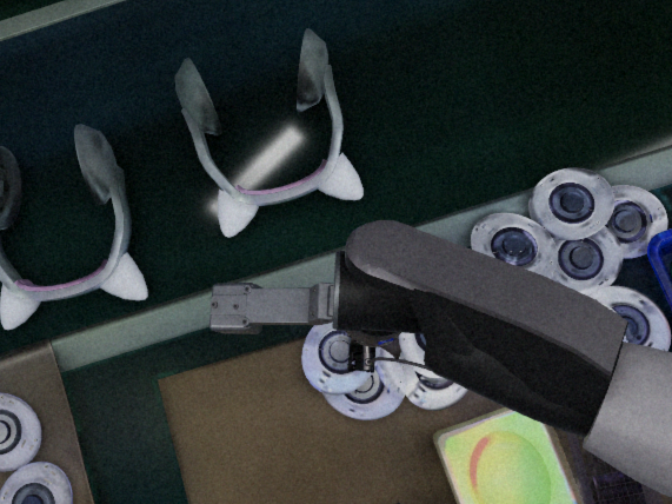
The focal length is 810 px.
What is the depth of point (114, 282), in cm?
93.0
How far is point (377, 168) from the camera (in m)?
0.97
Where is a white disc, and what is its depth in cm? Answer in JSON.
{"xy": [47, 492], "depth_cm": 90.9}
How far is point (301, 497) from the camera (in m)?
0.90
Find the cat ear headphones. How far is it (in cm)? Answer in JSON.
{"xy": [194, 110], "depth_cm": 92.5}
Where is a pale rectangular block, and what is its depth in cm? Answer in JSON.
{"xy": [513, 469], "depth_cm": 86.6}
